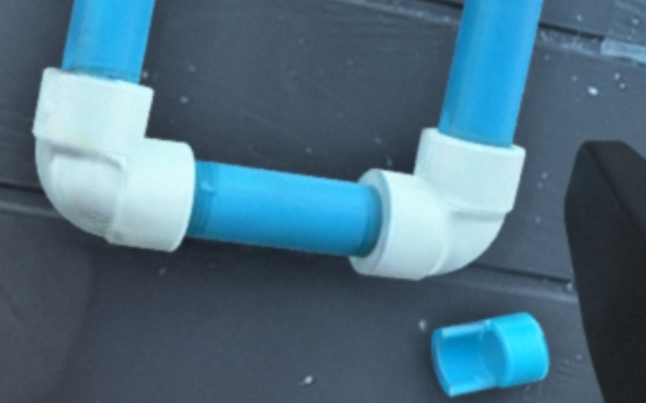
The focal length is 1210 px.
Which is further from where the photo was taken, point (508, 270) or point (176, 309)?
point (508, 270)

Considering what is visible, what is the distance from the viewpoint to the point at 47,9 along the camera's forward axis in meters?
0.335

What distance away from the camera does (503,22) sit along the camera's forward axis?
1.128 feet

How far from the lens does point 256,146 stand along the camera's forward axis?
1.185 feet

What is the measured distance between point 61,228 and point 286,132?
0.240ft

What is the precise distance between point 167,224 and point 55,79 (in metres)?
0.048

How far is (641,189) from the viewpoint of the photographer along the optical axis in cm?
11.7

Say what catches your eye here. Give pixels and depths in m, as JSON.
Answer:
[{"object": "blue pipe assembly", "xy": [133, 205], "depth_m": 0.313}]

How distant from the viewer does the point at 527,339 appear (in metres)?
0.376

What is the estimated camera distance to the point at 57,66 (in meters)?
0.338

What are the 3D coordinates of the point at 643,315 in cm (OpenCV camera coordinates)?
(2.8, 1.0, 11.2)

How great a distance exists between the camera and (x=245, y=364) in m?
0.367

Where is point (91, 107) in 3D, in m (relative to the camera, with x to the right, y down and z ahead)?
(-0.059, -0.024, 0.307)

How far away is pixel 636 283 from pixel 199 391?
0.263 m

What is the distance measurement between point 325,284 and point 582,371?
94 millimetres

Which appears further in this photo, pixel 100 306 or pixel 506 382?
pixel 506 382

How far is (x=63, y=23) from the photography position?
0.337m

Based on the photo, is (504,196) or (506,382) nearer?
(504,196)
